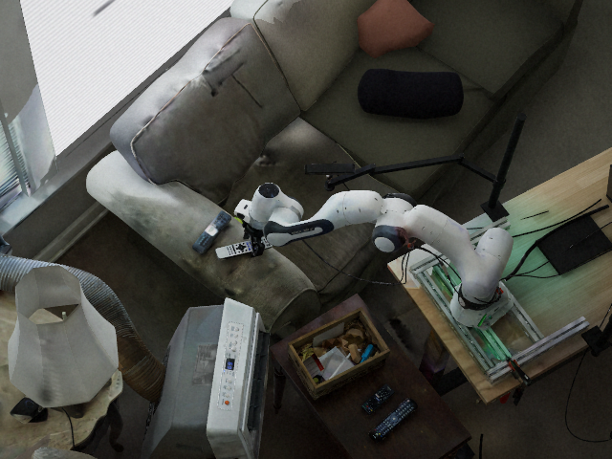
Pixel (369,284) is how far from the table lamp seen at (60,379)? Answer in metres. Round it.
1.8

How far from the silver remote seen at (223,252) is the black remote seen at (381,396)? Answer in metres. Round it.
0.8

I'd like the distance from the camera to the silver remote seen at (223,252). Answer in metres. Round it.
4.4

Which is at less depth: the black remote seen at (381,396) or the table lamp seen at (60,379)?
table lamp

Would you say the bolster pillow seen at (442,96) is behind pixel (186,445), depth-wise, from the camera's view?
yes

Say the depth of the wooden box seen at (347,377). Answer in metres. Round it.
4.2

